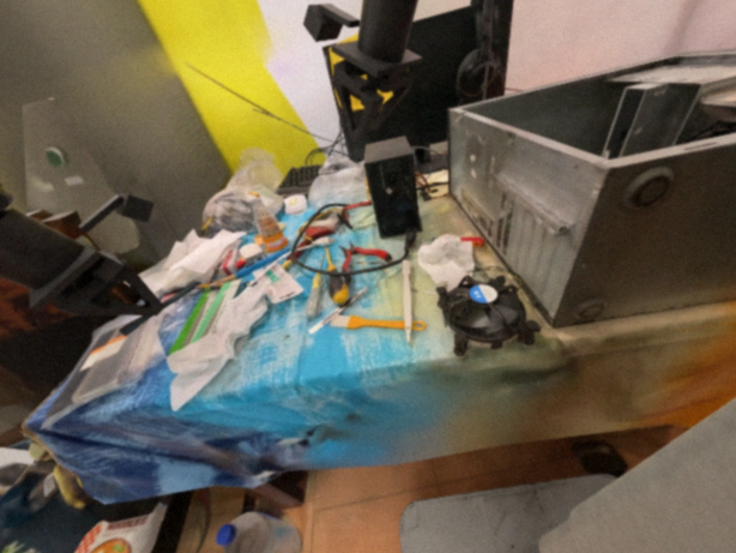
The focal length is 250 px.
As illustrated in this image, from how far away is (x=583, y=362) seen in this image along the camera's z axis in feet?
1.004

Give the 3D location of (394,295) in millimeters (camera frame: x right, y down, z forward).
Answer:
(43, 30, 399)

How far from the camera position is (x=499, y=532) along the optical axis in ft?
1.683

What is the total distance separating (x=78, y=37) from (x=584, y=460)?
197.8 cm

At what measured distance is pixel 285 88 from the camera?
2.850 ft

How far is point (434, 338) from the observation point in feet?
1.061

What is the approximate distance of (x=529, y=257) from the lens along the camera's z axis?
321 millimetres

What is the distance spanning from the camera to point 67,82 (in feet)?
2.802

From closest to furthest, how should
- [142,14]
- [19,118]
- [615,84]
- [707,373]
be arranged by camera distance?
[707,373] < [615,84] < [142,14] < [19,118]

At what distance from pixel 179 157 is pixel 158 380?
98.4 centimetres

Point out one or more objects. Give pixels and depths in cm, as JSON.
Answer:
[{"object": "crumpled white sheet", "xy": [247, 304], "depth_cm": 41.9}]

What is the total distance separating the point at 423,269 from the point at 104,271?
389 mm

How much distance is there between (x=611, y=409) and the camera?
400mm

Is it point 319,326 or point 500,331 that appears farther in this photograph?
point 319,326

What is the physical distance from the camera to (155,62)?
2.707ft

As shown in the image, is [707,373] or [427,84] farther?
[427,84]

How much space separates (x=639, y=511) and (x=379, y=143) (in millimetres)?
589

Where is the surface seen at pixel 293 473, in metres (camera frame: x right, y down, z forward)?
(-0.229, 0.605, 0.790)
